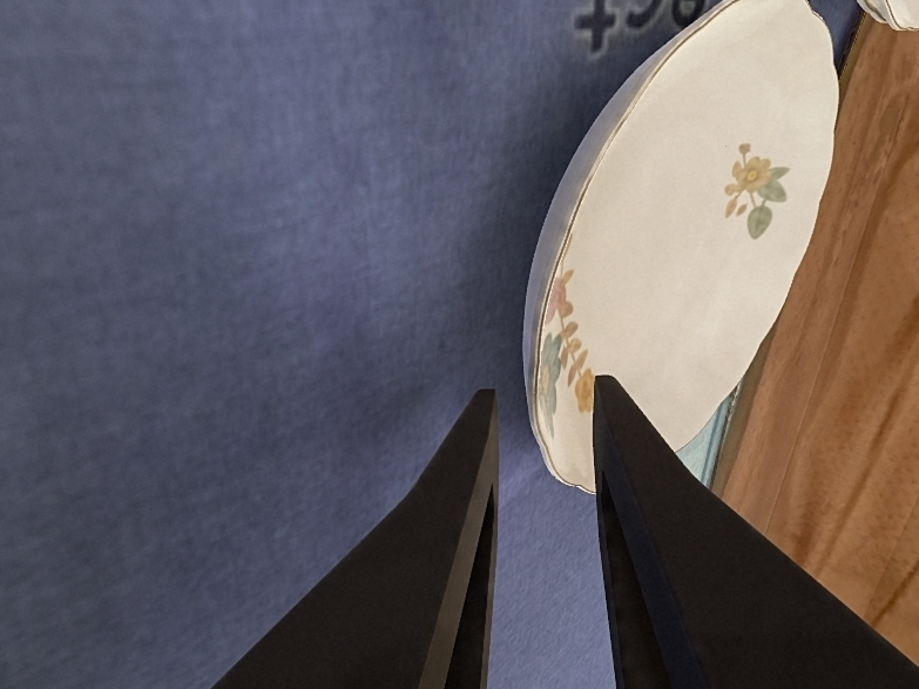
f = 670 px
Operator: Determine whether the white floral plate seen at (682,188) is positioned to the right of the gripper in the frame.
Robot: Yes.
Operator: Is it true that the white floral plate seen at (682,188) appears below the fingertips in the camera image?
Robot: No.
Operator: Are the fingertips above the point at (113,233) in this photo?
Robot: No.
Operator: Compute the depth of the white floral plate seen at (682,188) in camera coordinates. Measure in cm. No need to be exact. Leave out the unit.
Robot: 16
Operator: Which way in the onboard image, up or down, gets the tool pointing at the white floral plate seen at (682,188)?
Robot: up
